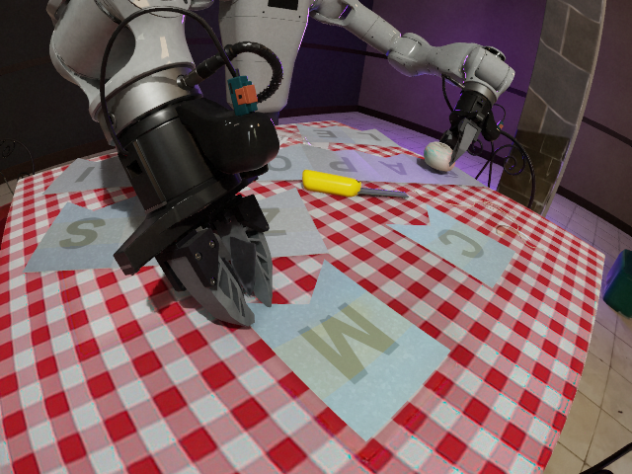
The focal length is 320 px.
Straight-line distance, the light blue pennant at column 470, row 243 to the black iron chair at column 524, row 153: 57 centimetres.
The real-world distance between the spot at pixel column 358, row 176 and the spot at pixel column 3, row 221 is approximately 119 centimetres.
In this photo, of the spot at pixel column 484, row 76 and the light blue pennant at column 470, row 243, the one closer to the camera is the light blue pennant at column 470, row 243.
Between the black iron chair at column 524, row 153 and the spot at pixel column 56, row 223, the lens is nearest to the spot at pixel column 56, row 223.
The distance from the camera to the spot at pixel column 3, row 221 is 74 centimetres.
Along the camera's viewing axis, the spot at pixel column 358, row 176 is 52 centimetres out.
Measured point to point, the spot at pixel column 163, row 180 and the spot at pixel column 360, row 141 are 60 centimetres apart.
